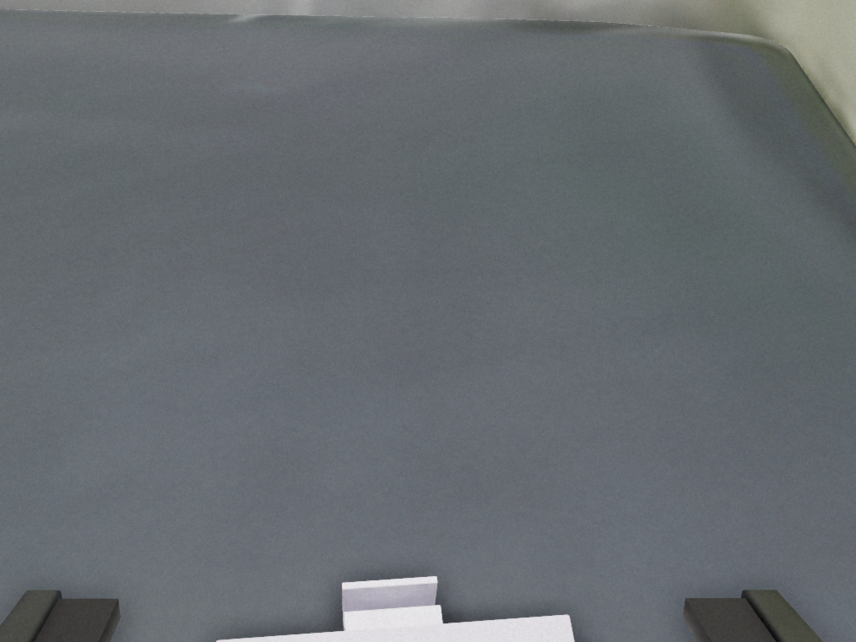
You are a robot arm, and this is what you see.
How far sideways, vertically and forward or back is point (846, 411) from the tool tip?
(a) right 85 millimetres; up 12 millimetres; forward 48 millimetres (b) left 85 millimetres; up 12 millimetres; forward 48 millimetres
a
Give the horizontal offset in the image from the fingertips to point (242, 242).
(a) right 33 millimetres (b) left 33 millimetres
b
How far does point (56, 510) sit from the gripper fingertips?
(a) 20 millimetres (b) 29 millimetres (c) 62 millimetres (d) 43 millimetres
c
Please tell me the depth of point (242, 242) as seen from the camera.
(a) 305 millimetres (b) 201 millimetres (c) 133 millimetres
b
